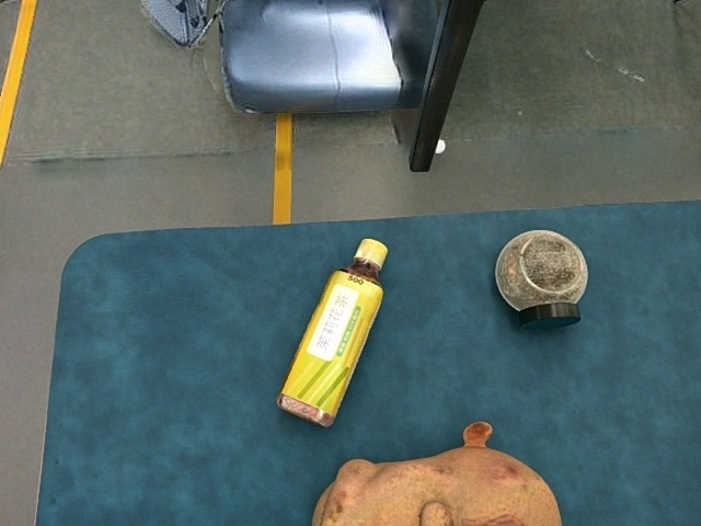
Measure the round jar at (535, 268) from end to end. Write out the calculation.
Real span: about 9.4 cm
Endpoints: (495, 274), (585, 262)
Span in the image = sqrt((585 - 495)^2 + (274 - 262)^2) = 91 px
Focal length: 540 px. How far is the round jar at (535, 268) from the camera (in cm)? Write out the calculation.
Depth = focal length * real span / span in the image = 540 * 9.4 / 91 = 55.8 cm
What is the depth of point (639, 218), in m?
0.665
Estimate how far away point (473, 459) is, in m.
0.462
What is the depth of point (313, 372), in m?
0.537
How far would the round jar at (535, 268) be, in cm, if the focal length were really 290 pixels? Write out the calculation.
Depth = focal length * real span / span in the image = 290 * 9.4 / 91 = 30.0 cm
